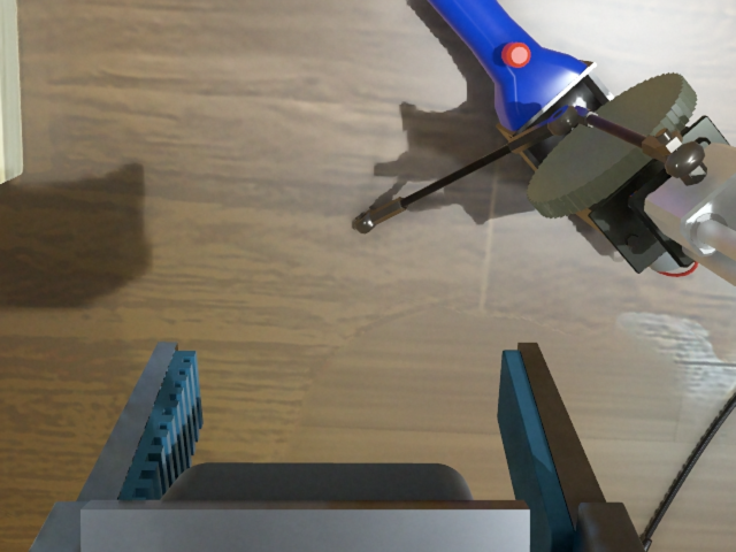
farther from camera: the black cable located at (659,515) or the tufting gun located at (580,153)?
black cable
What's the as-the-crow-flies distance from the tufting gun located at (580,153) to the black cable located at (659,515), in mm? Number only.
272
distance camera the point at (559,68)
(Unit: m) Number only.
0.436
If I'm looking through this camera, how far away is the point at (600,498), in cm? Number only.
12.2
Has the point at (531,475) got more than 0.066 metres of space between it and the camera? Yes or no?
Yes.
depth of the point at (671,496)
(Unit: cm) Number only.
55.3
